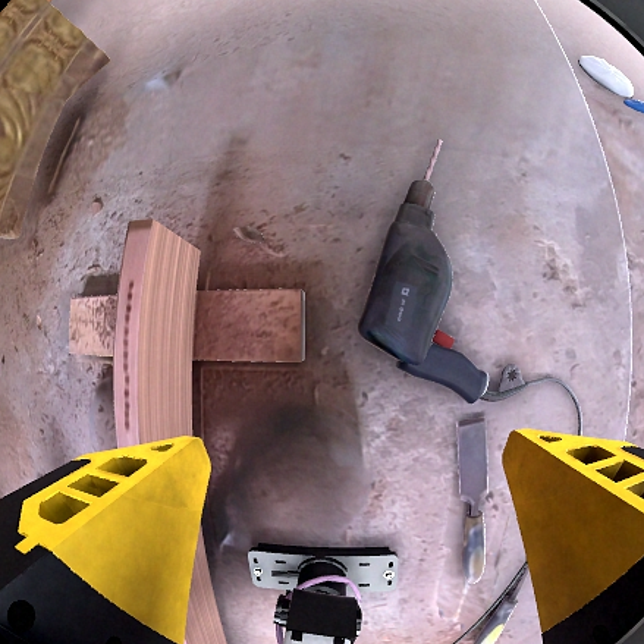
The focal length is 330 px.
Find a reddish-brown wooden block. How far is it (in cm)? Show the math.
Location: (247, 316)
Opposite edges: (248, 289), (248, 360)
Apparent span = 360 − 289 = 71 px
Real span ≈ 8.1 cm
Depth = focal length × real span / apparent span = 330 × 8.1 / 71 = 37.6 cm
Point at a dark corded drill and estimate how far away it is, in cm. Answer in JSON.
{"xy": [424, 276], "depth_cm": 33.9}
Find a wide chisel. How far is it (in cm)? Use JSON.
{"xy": [471, 446], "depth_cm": 37.9}
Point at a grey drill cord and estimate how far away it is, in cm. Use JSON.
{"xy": [520, 386], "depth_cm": 38.4}
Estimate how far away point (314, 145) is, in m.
0.404
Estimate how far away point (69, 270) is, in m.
0.377
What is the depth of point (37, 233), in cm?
37.7
